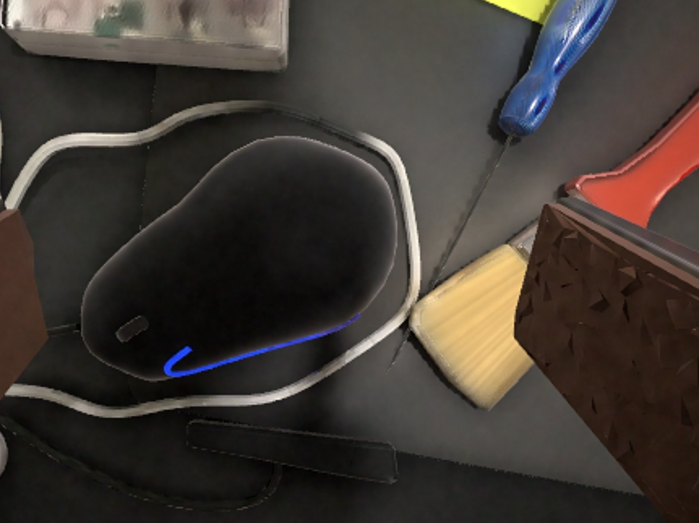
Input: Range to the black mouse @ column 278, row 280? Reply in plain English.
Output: The distance between the lens and the black mouse @ column 278, row 280 is 14.4 cm.
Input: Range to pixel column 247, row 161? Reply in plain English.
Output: The distance between the lens and pixel column 247, row 161 is 14.8 cm.
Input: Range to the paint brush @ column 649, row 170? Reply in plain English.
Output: The distance between the lens and the paint brush @ column 649, row 170 is 19.4 cm.
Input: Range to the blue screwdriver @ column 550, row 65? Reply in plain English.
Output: The distance between the lens and the blue screwdriver @ column 550, row 65 is 18.9 cm.
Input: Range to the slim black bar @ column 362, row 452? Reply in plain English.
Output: The distance between the lens and the slim black bar @ column 362, row 452 is 17.9 cm.
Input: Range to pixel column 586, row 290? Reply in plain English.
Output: The distance between the lens and pixel column 586, row 290 is 7.5 cm.
